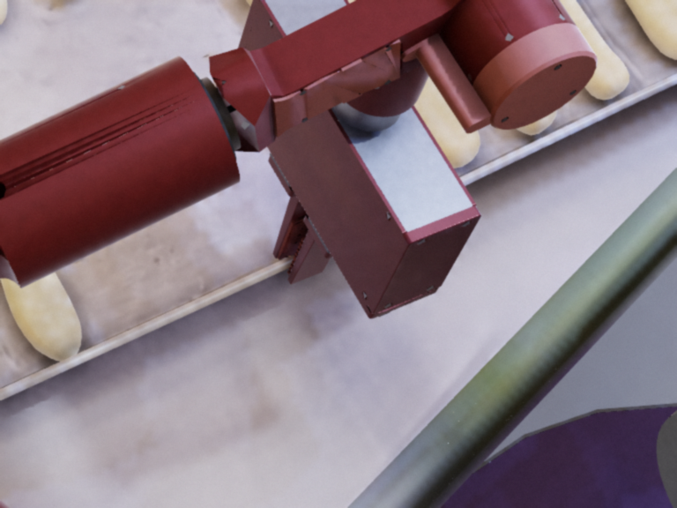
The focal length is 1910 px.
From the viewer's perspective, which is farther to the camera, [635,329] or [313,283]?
[635,329]

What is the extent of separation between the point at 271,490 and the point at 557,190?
0.260m

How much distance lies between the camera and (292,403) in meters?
1.109

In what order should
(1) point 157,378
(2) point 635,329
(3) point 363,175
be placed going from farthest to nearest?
(2) point 635,329 > (1) point 157,378 > (3) point 363,175

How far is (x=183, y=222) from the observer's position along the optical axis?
113.7cm

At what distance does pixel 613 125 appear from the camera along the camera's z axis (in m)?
1.194

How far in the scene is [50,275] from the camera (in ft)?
3.589

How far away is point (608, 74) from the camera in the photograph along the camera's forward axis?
116.3 cm

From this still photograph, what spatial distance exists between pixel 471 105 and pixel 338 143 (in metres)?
0.160

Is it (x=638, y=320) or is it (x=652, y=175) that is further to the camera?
(x=638, y=320)

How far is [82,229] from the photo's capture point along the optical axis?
783 millimetres

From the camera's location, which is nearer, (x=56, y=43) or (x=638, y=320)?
(x=56, y=43)

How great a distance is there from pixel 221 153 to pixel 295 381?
34.3 centimetres

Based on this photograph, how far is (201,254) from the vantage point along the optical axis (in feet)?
3.704

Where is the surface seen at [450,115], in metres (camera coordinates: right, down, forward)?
(0.067, -0.083, 1.147)

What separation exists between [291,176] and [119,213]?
0.248 metres

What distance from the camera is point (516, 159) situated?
1.134 meters

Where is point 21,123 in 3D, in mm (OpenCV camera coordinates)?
(-192, -79, 1161)

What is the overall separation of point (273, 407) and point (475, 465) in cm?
12.7

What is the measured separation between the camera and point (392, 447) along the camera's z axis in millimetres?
1101

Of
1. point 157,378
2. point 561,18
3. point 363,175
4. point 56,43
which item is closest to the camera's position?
point 561,18

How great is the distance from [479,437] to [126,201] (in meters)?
0.389

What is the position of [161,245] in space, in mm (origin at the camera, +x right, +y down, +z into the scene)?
(-104, -5, 1130)
